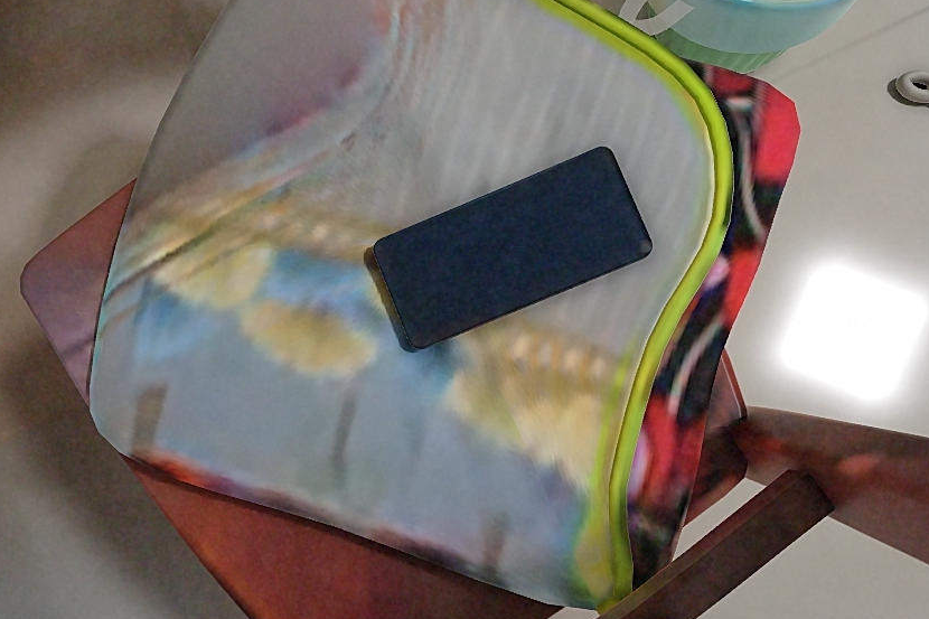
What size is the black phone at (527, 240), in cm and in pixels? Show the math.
Actual size ≈ 15.4 cm
Edge pixels: (391, 298), (633, 197)
Apparent size = √((633 − 391)² + (298 − 197)²) = 262 px
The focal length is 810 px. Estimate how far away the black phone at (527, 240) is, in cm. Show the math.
Distance = focal length × actual size ÷ apparent size = 810 × 15.4 ÷ 262 = 47.6 cm
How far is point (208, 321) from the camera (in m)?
0.511
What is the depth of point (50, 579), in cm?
99.4
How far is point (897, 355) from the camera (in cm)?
90.3
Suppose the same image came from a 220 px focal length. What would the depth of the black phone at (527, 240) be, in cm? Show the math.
Distance = focal length × actual size ÷ apparent size = 220 × 15.4 ÷ 262 = 12.9 cm
